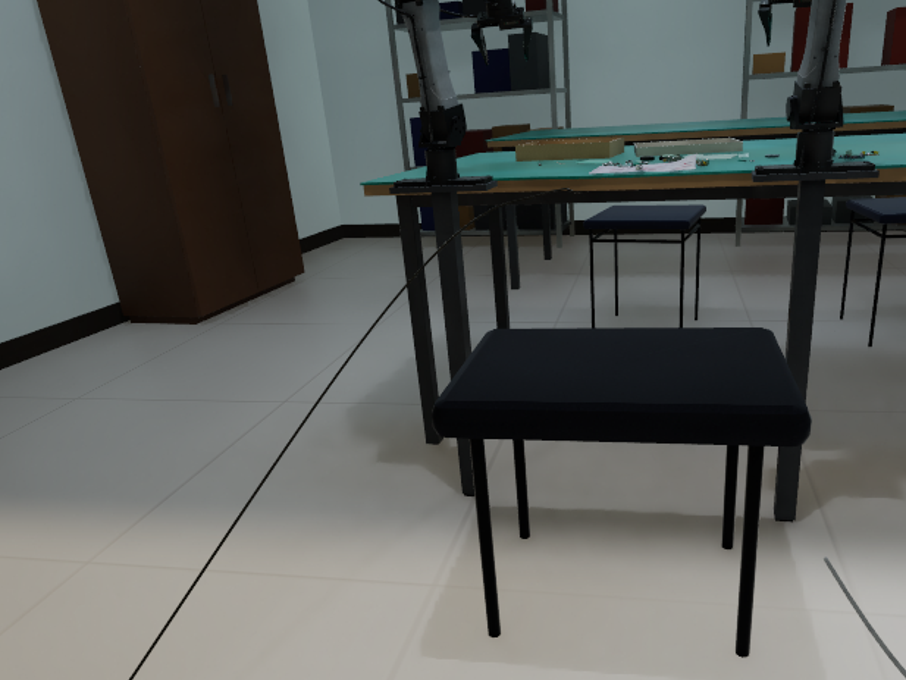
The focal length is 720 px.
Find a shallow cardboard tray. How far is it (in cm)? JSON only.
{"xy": [715, 146], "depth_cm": 188.5}
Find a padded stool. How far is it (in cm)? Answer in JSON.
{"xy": [583, 385], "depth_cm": 112.3}
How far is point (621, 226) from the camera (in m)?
2.58
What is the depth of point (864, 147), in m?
1.78
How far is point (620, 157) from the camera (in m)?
1.93
